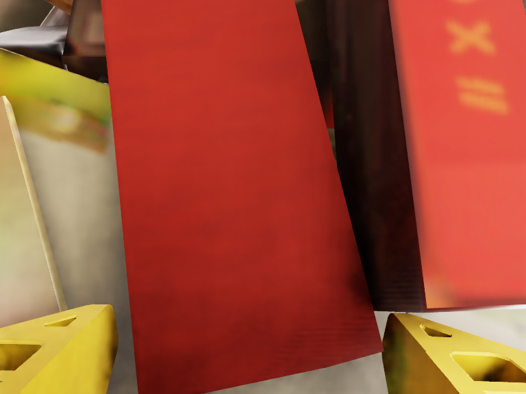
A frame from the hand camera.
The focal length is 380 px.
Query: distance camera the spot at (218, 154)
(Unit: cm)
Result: 9.2
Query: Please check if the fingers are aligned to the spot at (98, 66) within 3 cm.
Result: No
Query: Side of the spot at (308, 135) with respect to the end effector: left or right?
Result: right
